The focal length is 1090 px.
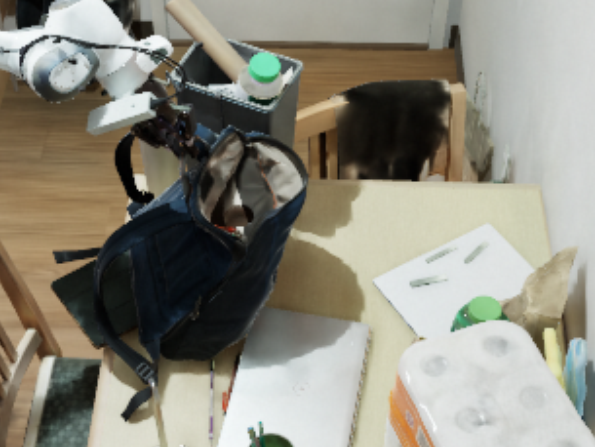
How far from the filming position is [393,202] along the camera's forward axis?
93.55 inches

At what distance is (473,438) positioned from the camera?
1666 millimetres

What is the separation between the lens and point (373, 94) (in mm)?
2444

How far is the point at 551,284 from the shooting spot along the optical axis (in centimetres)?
196.6

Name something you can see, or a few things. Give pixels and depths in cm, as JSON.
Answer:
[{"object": "navy blue backpack", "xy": [194, 321], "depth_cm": 201.2}, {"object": "brown cardboard tube", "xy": [219, 53], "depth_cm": 214.3}]

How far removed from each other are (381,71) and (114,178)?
1.01 m

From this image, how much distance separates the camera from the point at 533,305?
1967 millimetres

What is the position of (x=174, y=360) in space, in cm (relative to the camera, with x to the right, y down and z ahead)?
(-23.4, 25.9, 206.6)

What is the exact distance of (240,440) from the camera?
1.96m

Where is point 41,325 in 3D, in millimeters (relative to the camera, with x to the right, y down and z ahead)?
(-570, 226, 2409)

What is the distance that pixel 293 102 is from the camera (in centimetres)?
216.2

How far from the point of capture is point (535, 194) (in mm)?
2396
